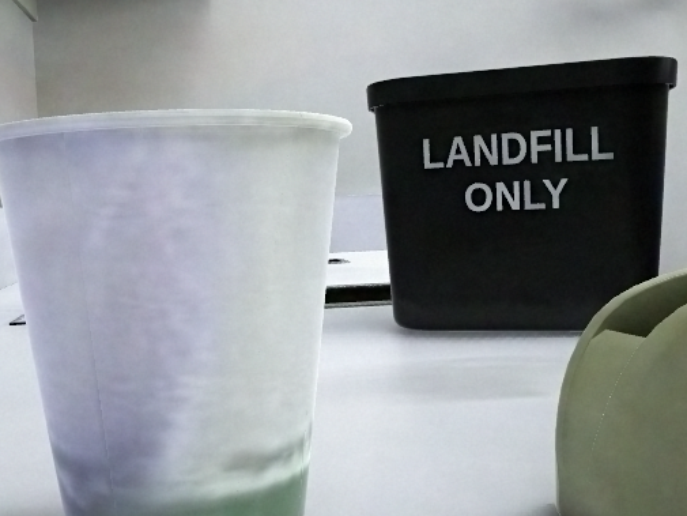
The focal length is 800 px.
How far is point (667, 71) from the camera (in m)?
0.475
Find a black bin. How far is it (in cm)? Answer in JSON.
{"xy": [547, 164], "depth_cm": 49.4}
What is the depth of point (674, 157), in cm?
145.9
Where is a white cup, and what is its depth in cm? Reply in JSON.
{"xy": [181, 328], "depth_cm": 16.5}
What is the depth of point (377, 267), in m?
1.055
